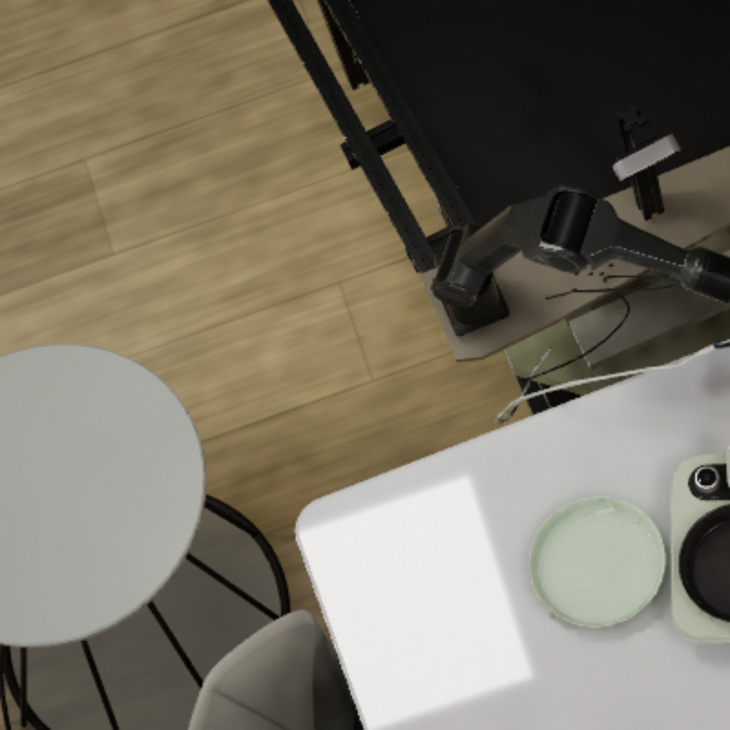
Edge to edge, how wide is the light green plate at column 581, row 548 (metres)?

0.18 metres

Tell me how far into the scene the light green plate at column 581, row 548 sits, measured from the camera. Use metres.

4.37 metres

